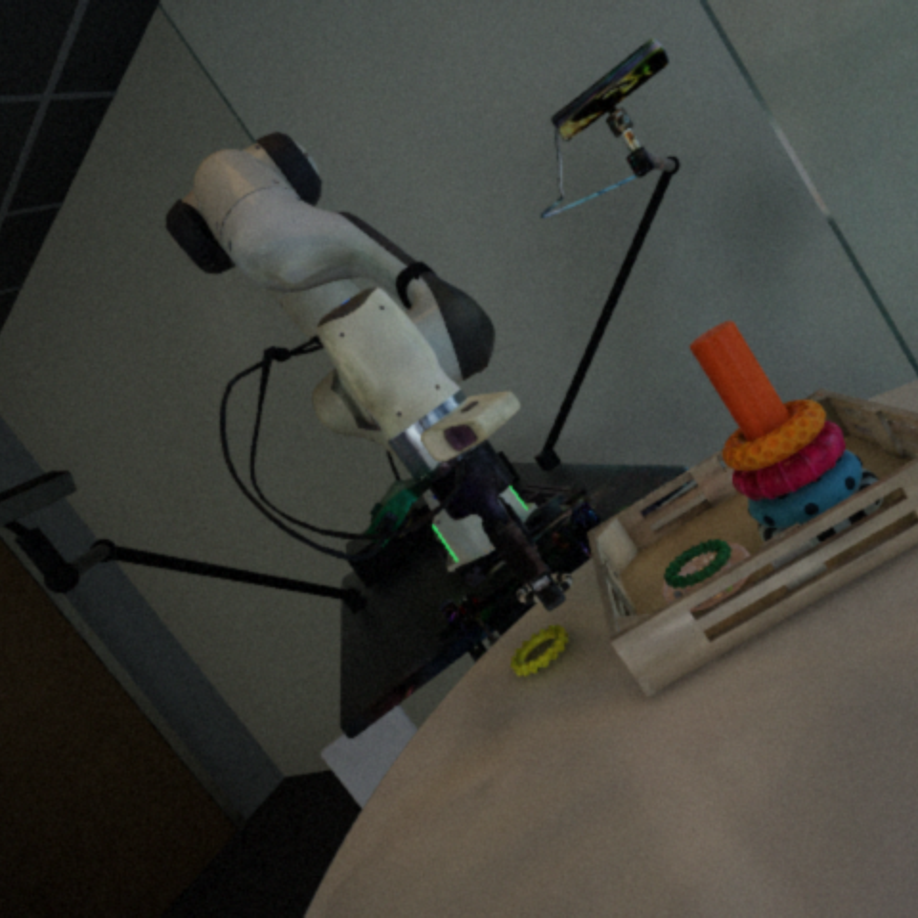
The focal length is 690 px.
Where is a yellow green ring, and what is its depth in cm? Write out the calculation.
Location: (540, 637)
Opposite edges: (516, 674), (563, 627)
Size in the image = sqrt((563 - 516)**2 + (674 - 627)**2) = 66 px
Real size ~ 6.6 cm
Depth = focal length * real size / size in the image = 690 * 6.6 / 66 = 69.0 cm
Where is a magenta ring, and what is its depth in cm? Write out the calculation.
Location: (821, 454)
Opposite edges: (742, 494), (843, 438)
Size in the image = sqrt((843 - 742)**2 + (494 - 438)**2) = 115 px
Real size ~ 8.9 cm
Depth = focal length * real size / size in the image = 690 * 8.9 / 115 = 53.4 cm
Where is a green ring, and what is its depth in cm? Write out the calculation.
Location: (687, 580)
Opposite edges: (665, 582), (728, 545)
Size in the image = sqrt((728 - 665)**2 + (582 - 545)**2) = 73 px
Real size ~ 6.3 cm
Depth = focal length * real size / size in the image = 690 * 6.3 / 73 = 59.5 cm
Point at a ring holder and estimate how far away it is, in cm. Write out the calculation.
Location: (746, 381)
Opposite edges: (719, 394), (760, 368)
Size in the image = sqrt((760 - 719)**2 + (394 - 368)**2) = 49 px
Real size ~ 3.8 cm
Depth = focal length * real size / size in the image = 690 * 3.8 / 49 = 53.5 cm
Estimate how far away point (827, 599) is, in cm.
50.8
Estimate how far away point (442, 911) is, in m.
0.46
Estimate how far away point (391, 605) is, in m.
1.41
